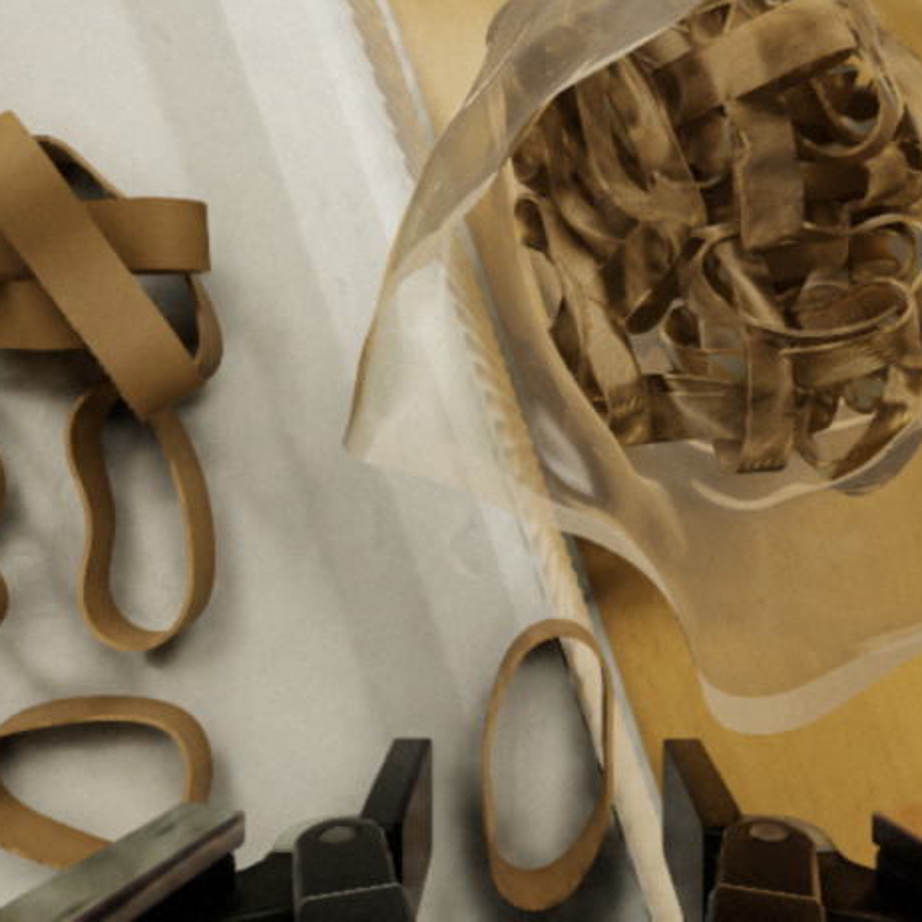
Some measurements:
1. Is the pointing axis of your fingers within 4.1 cm of the spot at column 44, row 857? Yes or no?
No
2. Align with the spot at column 658, row 805: left or right?
Right
3. Compute the depth of the rubber band at column 92, row 476 in camera coordinates. Use cm.
About 17.5 cm
4. Is the target, the rubber band at column 92, row 476, left or right of where the fingers are?
Left
5. How far in front of the tool tip does the spot at column 44, row 857 sit along the gripper's axis, ignoring sideways offset? Use cm.
About 1.0 cm
